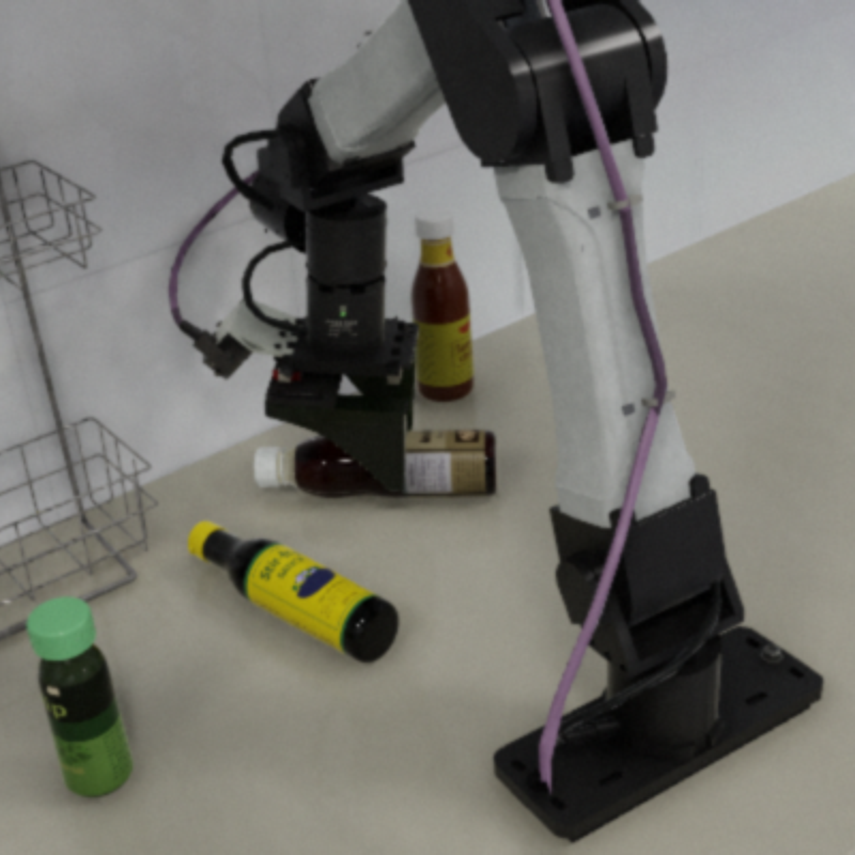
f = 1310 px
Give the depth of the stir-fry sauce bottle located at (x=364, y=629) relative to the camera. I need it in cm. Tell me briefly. About 83.8 centimeters from the camera.
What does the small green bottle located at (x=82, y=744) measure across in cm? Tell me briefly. About 4.1 centimeters, judging by the image.
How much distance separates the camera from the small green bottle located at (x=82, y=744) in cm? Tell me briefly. Somewhere near 75.7 centimeters.
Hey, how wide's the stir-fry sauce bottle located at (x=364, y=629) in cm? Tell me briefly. Maybe 4.4 centimeters.
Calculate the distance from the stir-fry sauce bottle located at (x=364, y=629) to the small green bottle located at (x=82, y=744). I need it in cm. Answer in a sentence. It comes to 19.3 centimeters.
